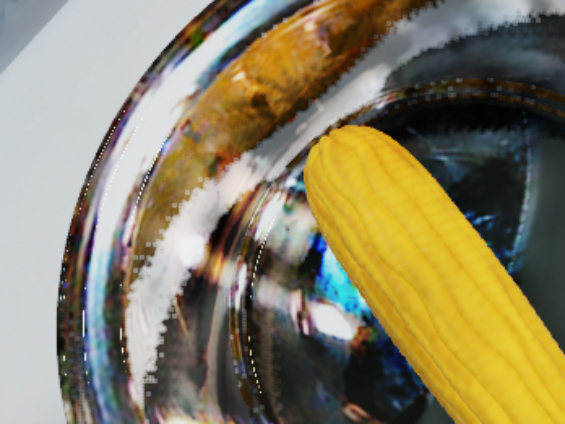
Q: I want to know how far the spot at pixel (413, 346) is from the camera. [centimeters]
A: 19.5 cm.
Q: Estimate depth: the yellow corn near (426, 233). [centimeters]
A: 19.8 cm.
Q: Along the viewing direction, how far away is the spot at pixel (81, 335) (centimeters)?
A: 19.8 cm.
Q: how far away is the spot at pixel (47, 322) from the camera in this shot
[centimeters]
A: 39.0 cm.
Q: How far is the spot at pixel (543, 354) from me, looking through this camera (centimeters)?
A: 17.5 cm.
